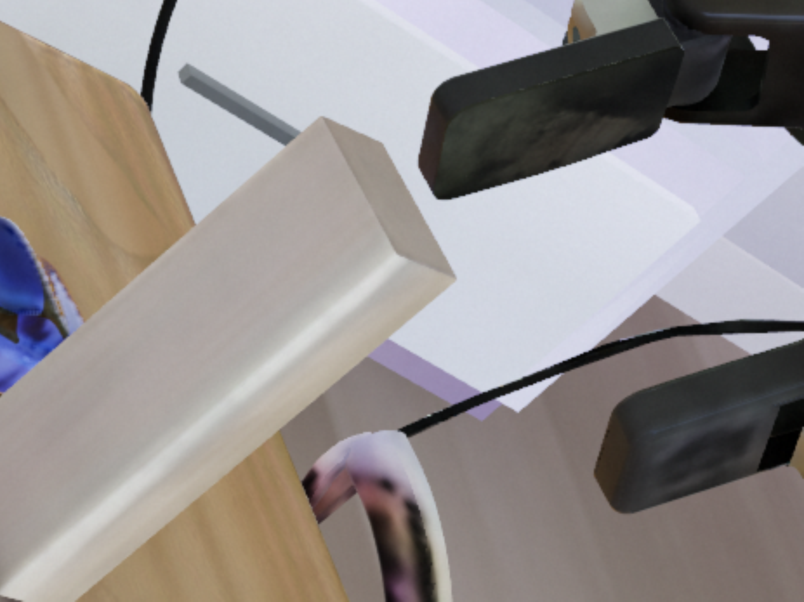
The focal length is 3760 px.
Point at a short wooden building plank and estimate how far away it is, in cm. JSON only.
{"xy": [285, 273], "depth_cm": 49.3}
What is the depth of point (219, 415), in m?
0.497
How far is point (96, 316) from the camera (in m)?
0.511
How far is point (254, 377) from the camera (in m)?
0.493
